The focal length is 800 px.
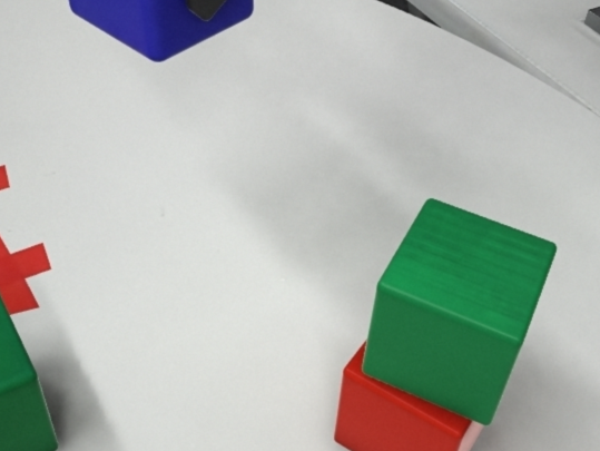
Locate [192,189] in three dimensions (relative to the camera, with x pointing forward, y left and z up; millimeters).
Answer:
(428, 56, 19)

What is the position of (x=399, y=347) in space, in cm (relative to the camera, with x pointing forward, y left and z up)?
(26.9, -3.4, -4.2)

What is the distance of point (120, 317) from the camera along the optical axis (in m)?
0.367

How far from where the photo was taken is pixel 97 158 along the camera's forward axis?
0.442 m

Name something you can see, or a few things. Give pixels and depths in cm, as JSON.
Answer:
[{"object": "green block", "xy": [463, 315], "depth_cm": 24.7}, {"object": "red block", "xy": [404, 447], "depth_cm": 29.7}]

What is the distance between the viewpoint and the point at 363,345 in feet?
0.982

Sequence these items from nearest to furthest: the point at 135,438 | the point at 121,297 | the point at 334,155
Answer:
the point at 135,438 < the point at 121,297 < the point at 334,155

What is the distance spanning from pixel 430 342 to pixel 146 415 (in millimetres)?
132

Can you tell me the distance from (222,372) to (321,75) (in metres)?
0.233

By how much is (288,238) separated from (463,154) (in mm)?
126

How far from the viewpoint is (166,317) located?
0.368 metres

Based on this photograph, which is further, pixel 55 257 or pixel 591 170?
pixel 591 170

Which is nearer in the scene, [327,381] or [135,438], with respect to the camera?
[135,438]

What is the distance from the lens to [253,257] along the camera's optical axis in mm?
396

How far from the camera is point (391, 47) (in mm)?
542

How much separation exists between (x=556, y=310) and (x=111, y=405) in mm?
208

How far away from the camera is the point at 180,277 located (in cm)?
38.5

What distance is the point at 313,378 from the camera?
0.348 m
